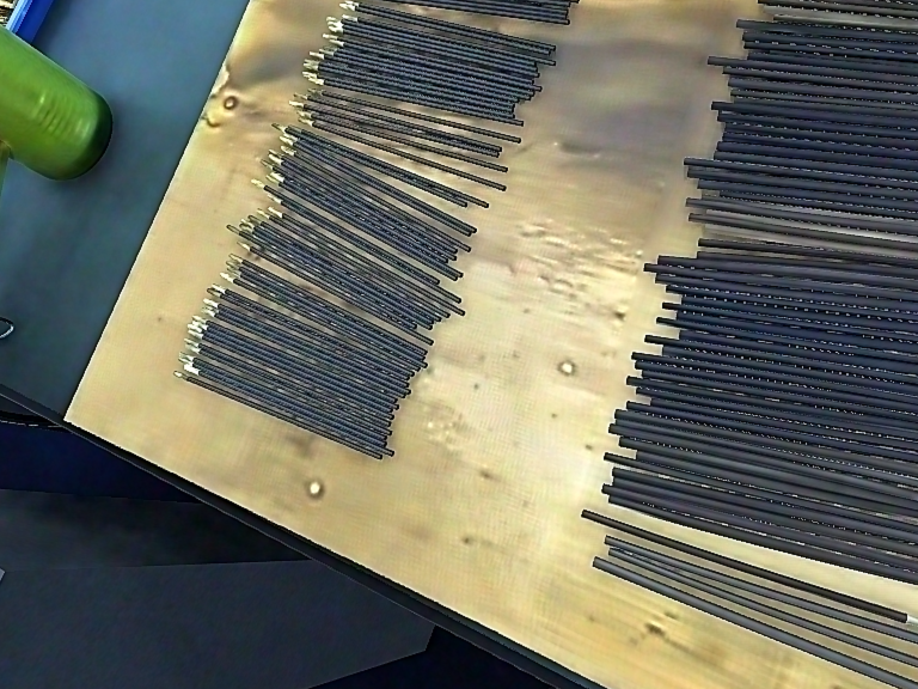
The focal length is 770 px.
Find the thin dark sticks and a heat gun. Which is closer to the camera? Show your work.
Thin dark sticks: at (742, 462), depth ~ 30.8 cm
Heat gun: at (46, 121), depth ~ 44.3 cm
Comparison: 30.8 < 44.3
Closer to the camera: thin dark sticks
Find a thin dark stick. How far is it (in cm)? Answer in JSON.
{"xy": [625, 558], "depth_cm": 31.4}
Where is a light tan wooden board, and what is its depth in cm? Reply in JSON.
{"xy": [661, 4], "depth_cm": 37.4}
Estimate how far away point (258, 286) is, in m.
0.41
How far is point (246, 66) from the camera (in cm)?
45.4
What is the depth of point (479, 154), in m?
0.39
